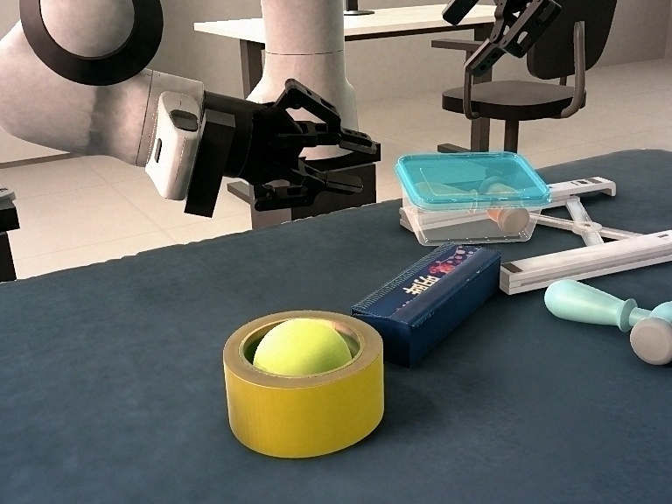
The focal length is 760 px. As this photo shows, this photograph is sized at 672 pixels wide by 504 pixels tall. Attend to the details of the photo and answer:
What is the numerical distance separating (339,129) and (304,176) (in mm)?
56

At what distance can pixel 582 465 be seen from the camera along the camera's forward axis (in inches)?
17.55

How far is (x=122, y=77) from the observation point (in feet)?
1.904

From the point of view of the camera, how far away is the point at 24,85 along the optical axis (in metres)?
0.628

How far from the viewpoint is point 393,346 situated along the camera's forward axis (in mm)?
554

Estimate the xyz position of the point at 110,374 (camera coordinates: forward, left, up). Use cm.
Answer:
(56.0, 16.6, -9.0)

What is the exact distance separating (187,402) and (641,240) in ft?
1.498

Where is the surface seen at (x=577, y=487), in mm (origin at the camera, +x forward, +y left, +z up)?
(427, -136, -132)

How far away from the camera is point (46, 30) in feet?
1.773

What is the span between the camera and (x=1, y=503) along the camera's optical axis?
431 millimetres

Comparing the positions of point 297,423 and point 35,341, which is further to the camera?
point 35,341

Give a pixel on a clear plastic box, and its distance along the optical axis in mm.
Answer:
[457,221], 749 mm

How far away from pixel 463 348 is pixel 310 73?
0.555 metres

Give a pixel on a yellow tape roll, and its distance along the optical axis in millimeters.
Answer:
(311,403), 447 millimeters

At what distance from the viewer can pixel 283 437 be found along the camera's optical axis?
45.5 centimetres

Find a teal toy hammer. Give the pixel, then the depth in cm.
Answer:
[659, 342], 53.3 cm

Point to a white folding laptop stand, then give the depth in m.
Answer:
(596, 252), 0.700 m

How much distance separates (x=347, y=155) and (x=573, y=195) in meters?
0.327

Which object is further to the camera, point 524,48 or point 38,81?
point 524,48

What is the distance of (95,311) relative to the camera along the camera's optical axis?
26.03 inches

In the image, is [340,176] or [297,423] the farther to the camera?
[340,176]

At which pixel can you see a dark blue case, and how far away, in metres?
(416,316), 0.553 metres
